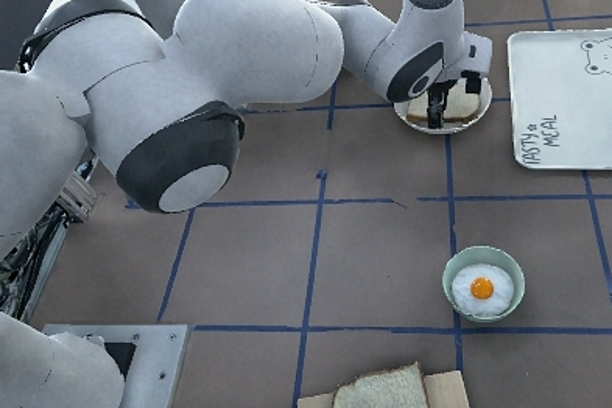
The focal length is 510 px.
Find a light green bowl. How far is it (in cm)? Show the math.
Location: (447, 279)
Endpoints: (455, 255), (511, 311)
Apparent size = sqrt((511 - 455)^2 + (311 - 255)^2) = 79 px
True size ≈ 11.7 cm
Depth = focal length * true size / apparent size = 510 * 11.7 / 79 = 75.5 cm
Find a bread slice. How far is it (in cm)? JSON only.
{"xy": [377, 407], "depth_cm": 69.7}
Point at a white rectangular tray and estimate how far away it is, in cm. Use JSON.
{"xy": [580, 126], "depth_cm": 96.0}
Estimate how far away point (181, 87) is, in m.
0.432
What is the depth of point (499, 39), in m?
1.126
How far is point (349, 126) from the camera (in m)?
1.031
